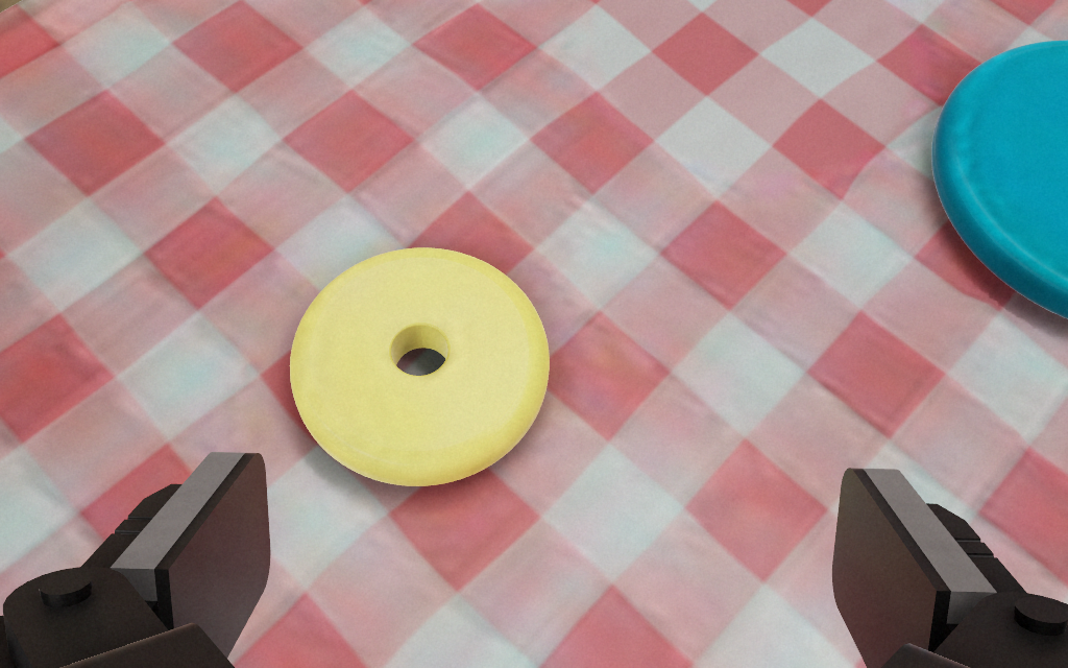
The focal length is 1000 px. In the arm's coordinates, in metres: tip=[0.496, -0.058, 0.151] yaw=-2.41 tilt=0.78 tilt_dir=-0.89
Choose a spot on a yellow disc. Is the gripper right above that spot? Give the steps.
Yellow disc: pixel (346, 388)
Where the gripper would land: (524, 658)
Gap right in the picture ≈ -0.053 m
Gap up in the picture ≈ 0.068 m
Picture right, in the arm's axes = (cos(yaw), sin(yaw)) = (cos(-2.41), sin(-2.41)) = (-0.744, -0.668)
Picture up, in the arm's axes = (-sin(yaw), cos(yaw)) = (0.668, -0.744)
Move = gap right · picture right + gap up · picture up = -0.053 · (-0.744, -0.668) + 0.068 · (0.668, -0.744) = (0.085, -0.015) m
Goal = tip + move = (0.496, -0.058) + (0.085, -0.015) = (0.581, -0.073) m
Length of the move = √(0.085² + (-0.015)²) = 0.086 m
Lined up (within 0.02 m)? 0.086 ≥ 0.02, so no
